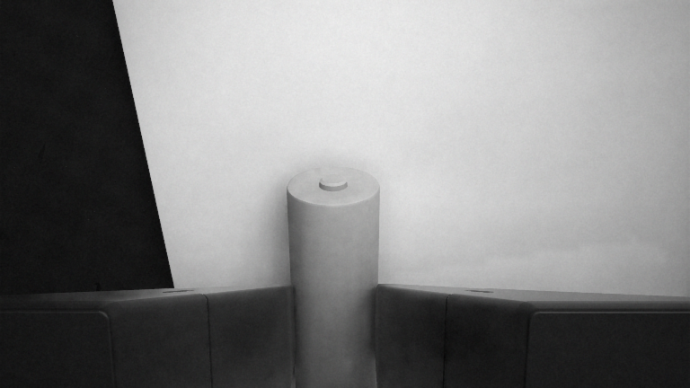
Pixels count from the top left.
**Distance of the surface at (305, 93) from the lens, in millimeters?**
I'd estimate 119 mm.

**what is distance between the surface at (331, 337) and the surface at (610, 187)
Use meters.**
My estimate is 0.060 m.

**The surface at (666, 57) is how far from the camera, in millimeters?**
The surface at (666, 57) sits about 116 mm away.

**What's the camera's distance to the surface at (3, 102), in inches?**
Around 5.0 in.

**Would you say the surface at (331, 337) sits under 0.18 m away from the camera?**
yes

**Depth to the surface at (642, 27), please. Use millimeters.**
Depth: 114 mm.

